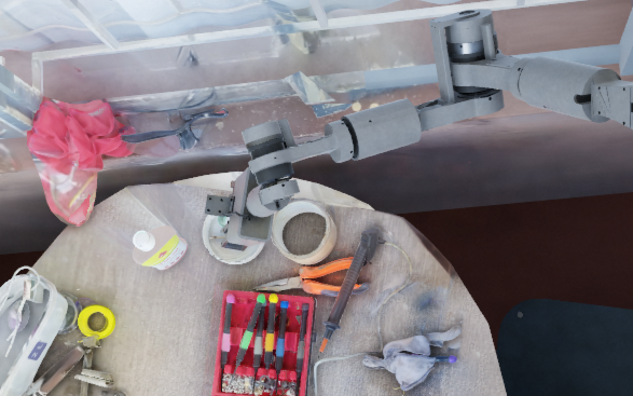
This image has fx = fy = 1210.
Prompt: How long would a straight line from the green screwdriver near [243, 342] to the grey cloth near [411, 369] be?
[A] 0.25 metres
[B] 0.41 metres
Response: [A]

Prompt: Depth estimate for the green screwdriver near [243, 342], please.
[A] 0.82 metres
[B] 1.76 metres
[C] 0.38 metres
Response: [B]

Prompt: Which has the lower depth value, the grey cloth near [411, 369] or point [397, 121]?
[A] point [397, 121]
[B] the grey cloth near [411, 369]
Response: [A]

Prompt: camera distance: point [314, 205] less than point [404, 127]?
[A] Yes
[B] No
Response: [B]

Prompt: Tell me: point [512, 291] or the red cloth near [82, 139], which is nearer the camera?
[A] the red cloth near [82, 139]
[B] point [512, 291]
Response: [A]

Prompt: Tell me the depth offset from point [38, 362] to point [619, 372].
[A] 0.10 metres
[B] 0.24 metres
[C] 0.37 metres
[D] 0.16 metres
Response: [C]

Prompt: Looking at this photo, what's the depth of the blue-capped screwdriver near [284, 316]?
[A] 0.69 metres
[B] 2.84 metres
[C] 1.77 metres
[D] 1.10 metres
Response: [C]

